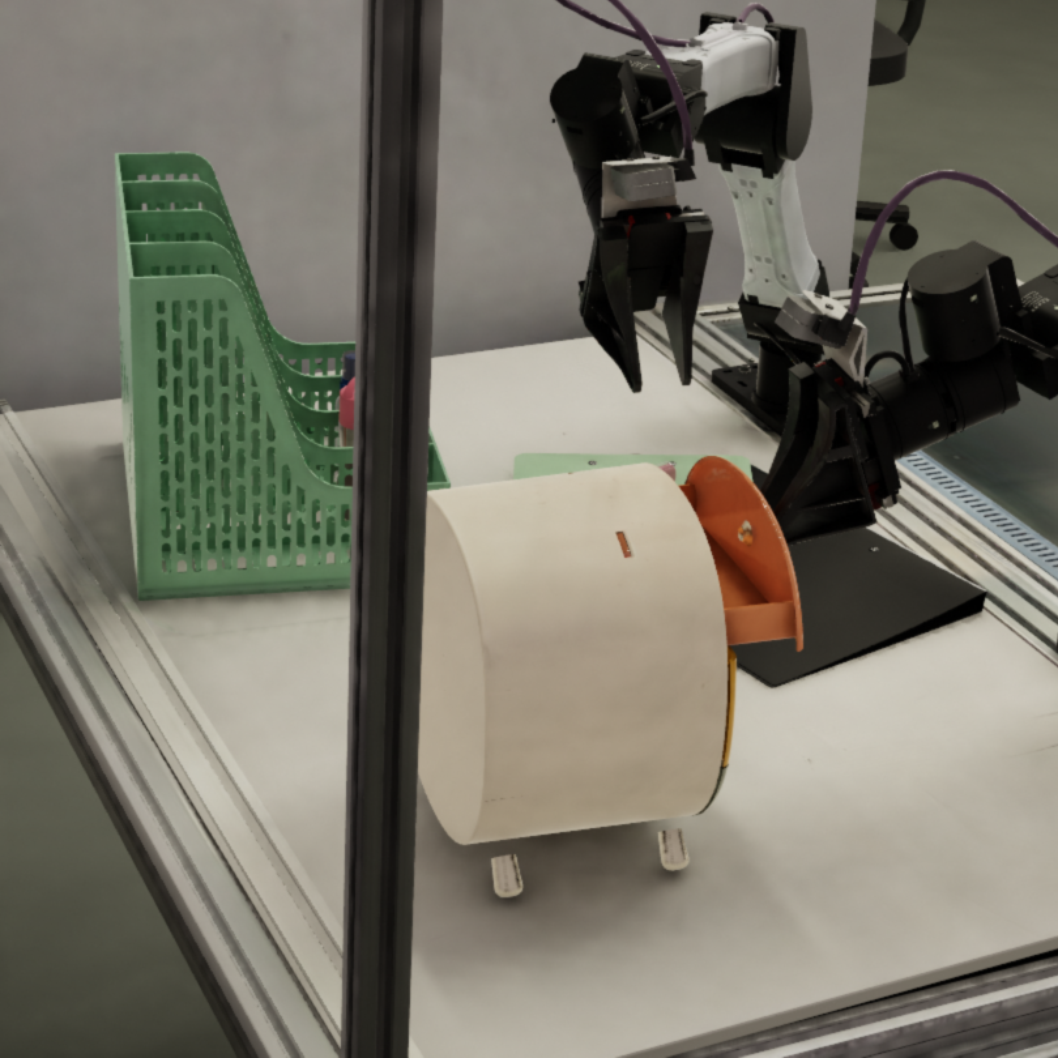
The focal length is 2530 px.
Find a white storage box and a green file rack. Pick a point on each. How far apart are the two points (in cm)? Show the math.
White storage box: pixel (557, 694), depth: about 162.1 cm
Green file rack: pixel (180, 457), depth: about 211.6 cm
Gap in the image plane: about 36.4 cm
Depth gap = 211.6 - 162.1 = 49.5 cm
Straight-line distance = sqrt(gap in the image plane^2 + depth gap^2) = sqrt(36.4^2 + 49.5^2) = 61.4 cm
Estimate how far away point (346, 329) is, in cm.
261.7
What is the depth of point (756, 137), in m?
2.22
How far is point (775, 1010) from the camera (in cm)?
160.6
